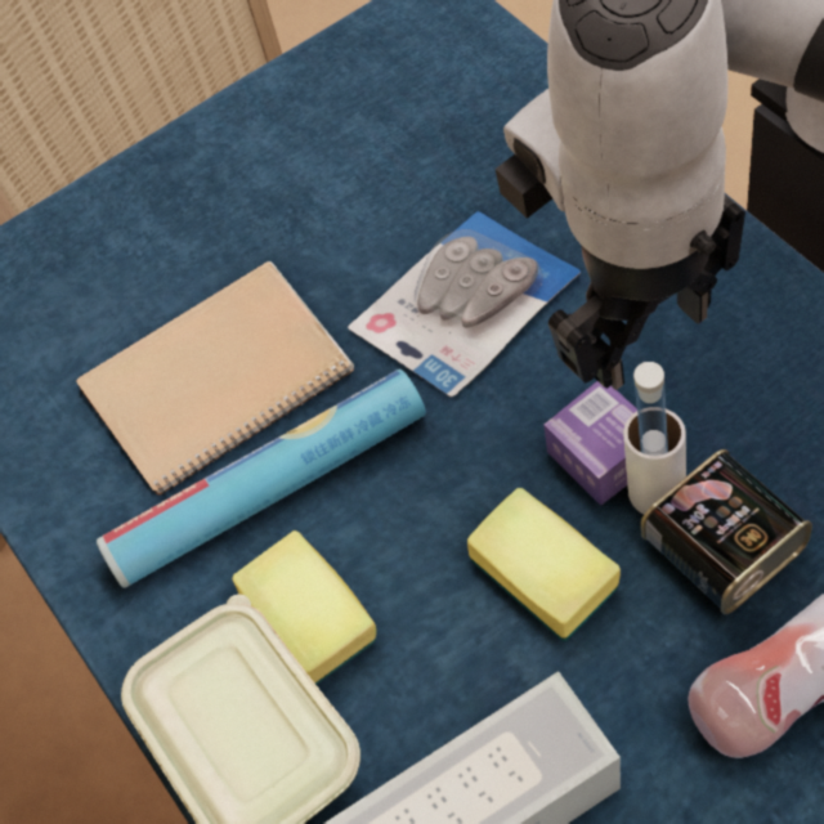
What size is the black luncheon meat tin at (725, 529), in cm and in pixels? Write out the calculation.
Real size: about 10.5 cm
Edges: (677, 484), (775, 575)
Size in the image = sqrt((775 - 677)^2 + (575 - 484)^2) = 134 px
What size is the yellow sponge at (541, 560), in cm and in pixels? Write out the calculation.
Real size: about 11.3 cm
Edges: (489, 514), (597, 609)
Size in the image = sqrt((597 - 489)^2 + (609 - 514)^2) = 144 px
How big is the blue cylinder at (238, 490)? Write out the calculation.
Real size: about 29.2 cm
Edges: (108, 564), (415, 390)
Size in the image = sqrt((415 - 108)^2 + (564 - 390)^2) = 353 px
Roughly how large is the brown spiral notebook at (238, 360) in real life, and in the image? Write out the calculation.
Real size: about 20.9 cm
Edges: (117, 439), (312, 312)
Size in the image = sqrt((312 - 117)^2 + (439 - 312)^2) = 233 px
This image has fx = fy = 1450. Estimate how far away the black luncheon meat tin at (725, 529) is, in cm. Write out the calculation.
Distance = focal length * real size / size in the image = 1450 * 10.5 / 134 = 113.6 cm
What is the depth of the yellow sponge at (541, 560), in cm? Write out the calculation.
Distance = focal length * real size / size in the image = 1450 * 11.3 / 144 = 113.8 cm
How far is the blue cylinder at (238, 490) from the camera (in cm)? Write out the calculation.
Distance = focal length * real size / size in the image = 1450 * 29.2 / 353 = 119.9 cm
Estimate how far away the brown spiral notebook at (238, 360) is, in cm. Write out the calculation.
Distance = focal length * real size / size in the image = 1450 * 20.9 / 233 = 130.1 cm
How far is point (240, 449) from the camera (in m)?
1.271
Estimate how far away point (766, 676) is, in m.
1.029
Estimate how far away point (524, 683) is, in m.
1.119
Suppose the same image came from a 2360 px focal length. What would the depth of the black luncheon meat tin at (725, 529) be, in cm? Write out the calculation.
Distance = focal length * real size / size in the image = 2360 * 10.5 / 134 = 184.9 cm
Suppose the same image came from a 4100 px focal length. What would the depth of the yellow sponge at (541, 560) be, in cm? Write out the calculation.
Distance = focal length * real size / size in the image = 4100 * 11.3 / 144 = 321.7 cm
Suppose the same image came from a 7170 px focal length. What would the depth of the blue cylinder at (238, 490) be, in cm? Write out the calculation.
Distance = focal length * real size / size in the image = 7170 * 29.2 / 353 = 593.1 cm
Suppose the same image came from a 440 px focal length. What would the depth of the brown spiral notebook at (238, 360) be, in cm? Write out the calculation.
Distance = focal length * real size / size in the image = 440 * 20.9 / 233 = 39.5 cm
